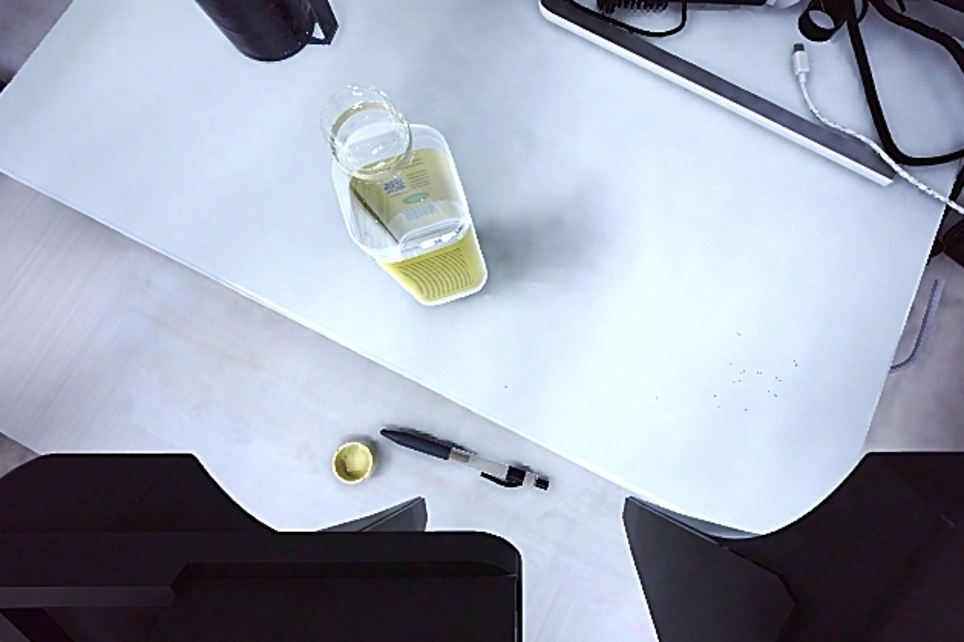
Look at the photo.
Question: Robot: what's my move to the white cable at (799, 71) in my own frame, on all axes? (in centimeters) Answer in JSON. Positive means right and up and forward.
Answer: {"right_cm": 22.1, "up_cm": 16.0, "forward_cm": 27.9}

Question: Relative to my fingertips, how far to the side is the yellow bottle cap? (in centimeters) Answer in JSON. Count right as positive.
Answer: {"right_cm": -14.1}

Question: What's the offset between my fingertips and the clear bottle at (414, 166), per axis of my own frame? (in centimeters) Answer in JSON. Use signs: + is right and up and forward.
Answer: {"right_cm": -4.3, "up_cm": 11.2, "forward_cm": 7.0}

